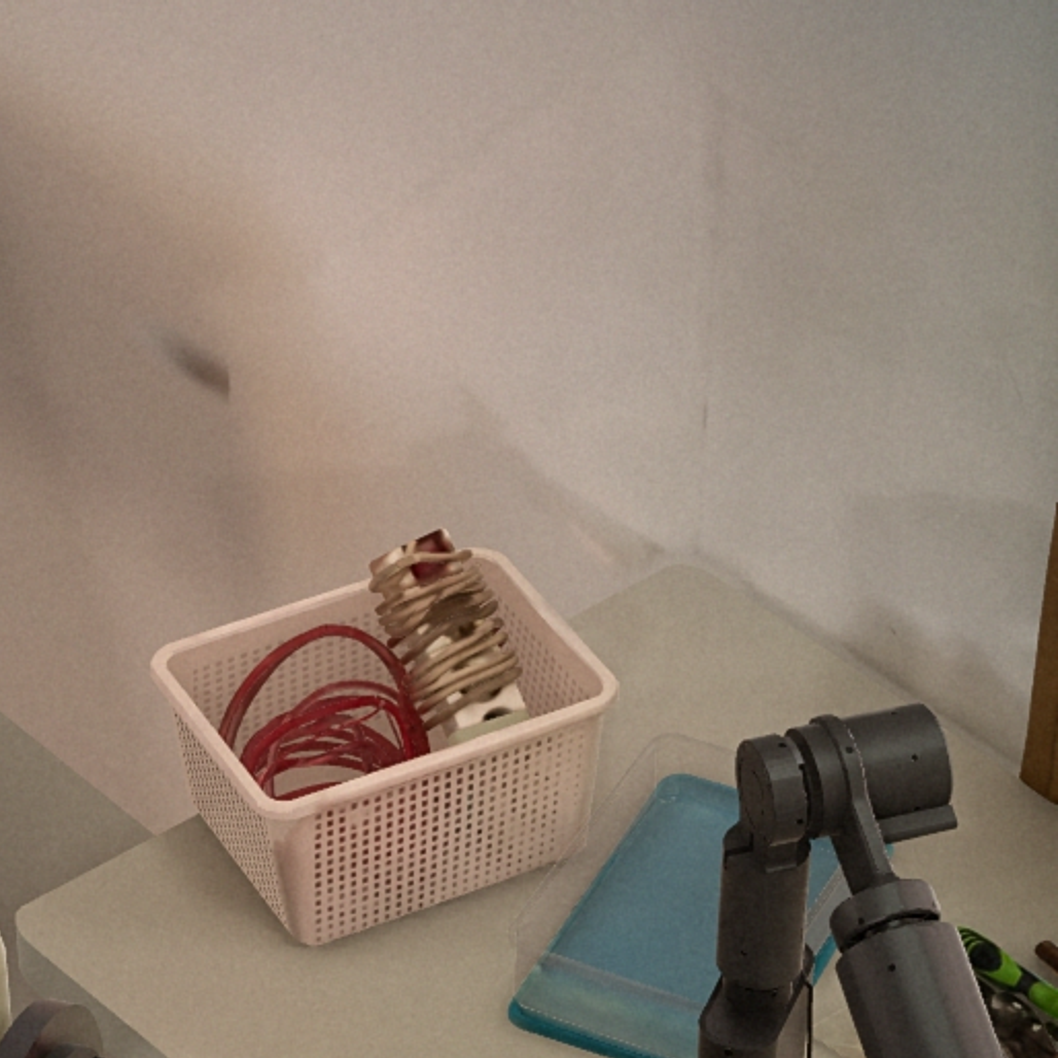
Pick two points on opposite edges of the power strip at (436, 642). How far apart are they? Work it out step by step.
True size ~ 7.3 cm
Edges: (401, 656), (501, 617)
Size in pixels = sqrt((501 - 401)**2 + (656 - 617)**2) = 107 px
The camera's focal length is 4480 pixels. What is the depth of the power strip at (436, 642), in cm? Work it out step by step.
Depth = focal length * true size / size in pixels = 4480 * 7.3 / 107 = 305.6 cm
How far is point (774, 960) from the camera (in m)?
2.379
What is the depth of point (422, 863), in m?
2.899
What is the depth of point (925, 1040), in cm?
225.0
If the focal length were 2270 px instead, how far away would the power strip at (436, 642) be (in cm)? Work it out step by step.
Depth = focal length * true size / size in pixels = 2270 * 7.3 / 107 = 154.9 cm
